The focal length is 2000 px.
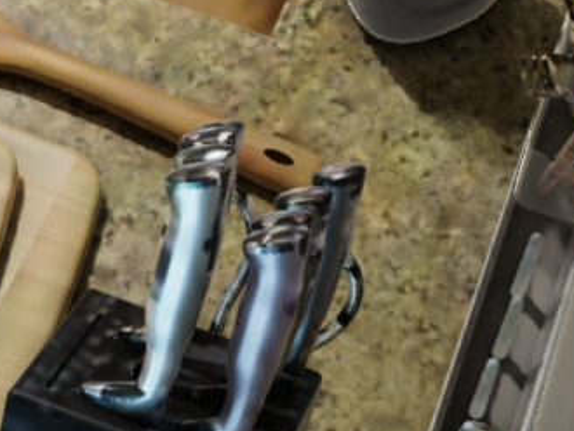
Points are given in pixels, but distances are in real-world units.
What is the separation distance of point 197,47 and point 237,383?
1.344 ft

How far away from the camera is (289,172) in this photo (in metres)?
1.209

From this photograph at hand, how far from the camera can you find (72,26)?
1273 mm

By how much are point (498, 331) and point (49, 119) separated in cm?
31.5

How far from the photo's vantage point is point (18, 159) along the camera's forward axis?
1.211m

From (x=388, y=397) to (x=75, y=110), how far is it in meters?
0.268

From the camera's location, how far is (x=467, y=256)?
121.3 centimetres

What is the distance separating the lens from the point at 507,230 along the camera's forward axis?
116.3 cm

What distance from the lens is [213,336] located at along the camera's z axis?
101.0 cm

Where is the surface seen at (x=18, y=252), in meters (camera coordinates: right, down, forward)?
(-0.159, 0.022, 1.183)

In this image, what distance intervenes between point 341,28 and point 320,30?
0.044 ft

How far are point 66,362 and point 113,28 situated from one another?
367 millimetres

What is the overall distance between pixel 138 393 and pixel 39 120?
1.174ft

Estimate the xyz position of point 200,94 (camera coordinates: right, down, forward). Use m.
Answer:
(-0.054, -0.076, 1.255)

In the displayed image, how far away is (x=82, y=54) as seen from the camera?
126.4 cm

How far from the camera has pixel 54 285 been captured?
46.25 inches

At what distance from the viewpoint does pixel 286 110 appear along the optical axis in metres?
1.252

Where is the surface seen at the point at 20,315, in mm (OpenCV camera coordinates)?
(-156, 58, 1166)
